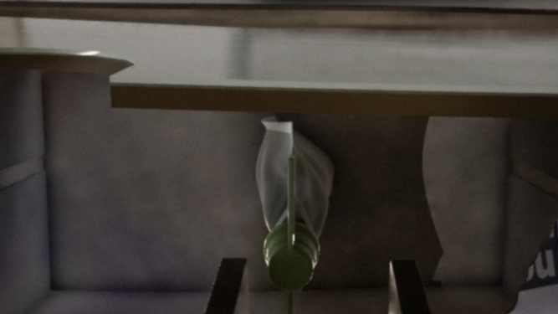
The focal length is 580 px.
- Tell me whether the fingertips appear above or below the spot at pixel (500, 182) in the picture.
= Below
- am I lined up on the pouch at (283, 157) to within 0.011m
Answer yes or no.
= No
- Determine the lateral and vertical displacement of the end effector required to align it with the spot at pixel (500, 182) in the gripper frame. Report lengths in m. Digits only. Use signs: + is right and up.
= [0.095, -0.023]
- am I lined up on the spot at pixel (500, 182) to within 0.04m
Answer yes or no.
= No
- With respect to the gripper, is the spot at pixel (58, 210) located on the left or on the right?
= left
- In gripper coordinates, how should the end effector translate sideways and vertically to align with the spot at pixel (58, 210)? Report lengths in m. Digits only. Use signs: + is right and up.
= [-0.134, -0.034]
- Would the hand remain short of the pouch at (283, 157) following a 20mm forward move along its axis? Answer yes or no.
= Yes
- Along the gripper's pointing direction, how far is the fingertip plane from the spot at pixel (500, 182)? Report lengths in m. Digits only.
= 0.136
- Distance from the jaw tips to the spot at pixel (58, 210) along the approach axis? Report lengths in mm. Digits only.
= 124
